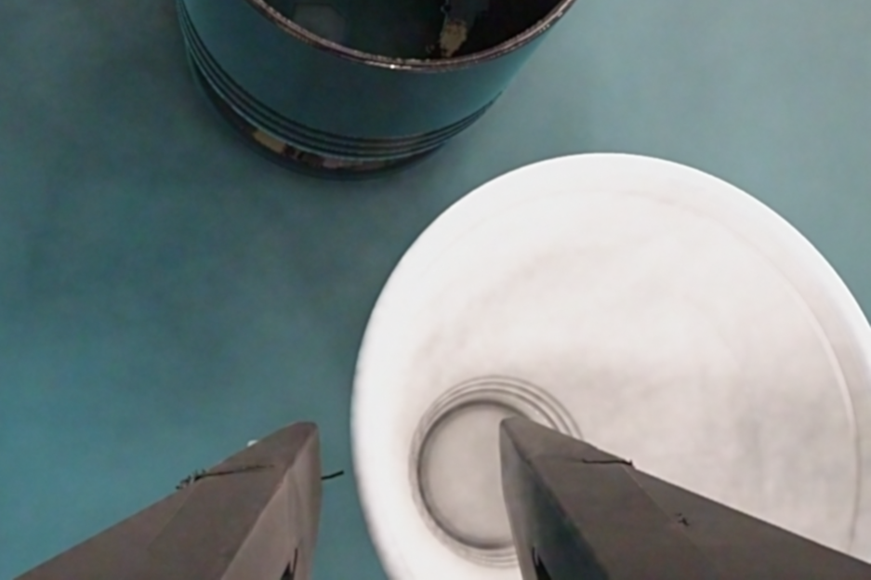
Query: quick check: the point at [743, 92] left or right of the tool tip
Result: Right
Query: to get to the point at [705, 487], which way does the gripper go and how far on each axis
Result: 2.1 in to the right, then 1.3 in down, then 0.9 in forward
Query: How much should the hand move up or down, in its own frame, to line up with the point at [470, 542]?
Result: 2.4 in down
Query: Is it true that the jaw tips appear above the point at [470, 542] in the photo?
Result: Yes
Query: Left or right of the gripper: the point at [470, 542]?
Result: Right
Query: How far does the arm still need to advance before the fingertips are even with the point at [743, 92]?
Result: 4.8 in
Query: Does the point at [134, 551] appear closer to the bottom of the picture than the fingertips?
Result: Yes
